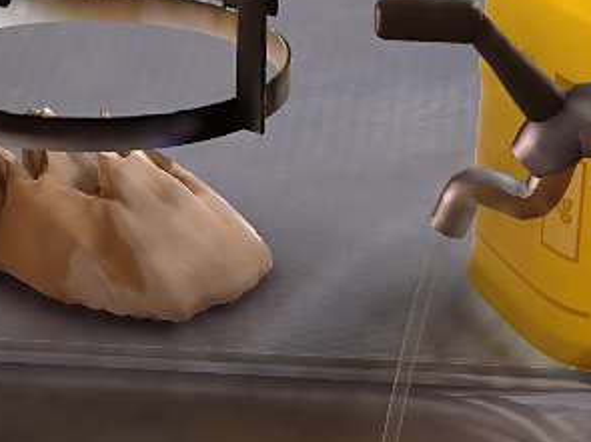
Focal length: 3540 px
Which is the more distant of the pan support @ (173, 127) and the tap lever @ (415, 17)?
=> pan support
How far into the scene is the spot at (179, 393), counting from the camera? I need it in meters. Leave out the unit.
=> 1.57
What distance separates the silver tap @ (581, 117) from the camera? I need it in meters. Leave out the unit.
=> 1.31
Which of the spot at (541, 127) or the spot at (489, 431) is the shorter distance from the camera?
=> spot at (541, 127)
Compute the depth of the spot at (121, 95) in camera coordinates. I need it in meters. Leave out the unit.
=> 1.92
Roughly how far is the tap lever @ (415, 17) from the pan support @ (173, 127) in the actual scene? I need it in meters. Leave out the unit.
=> 0.26
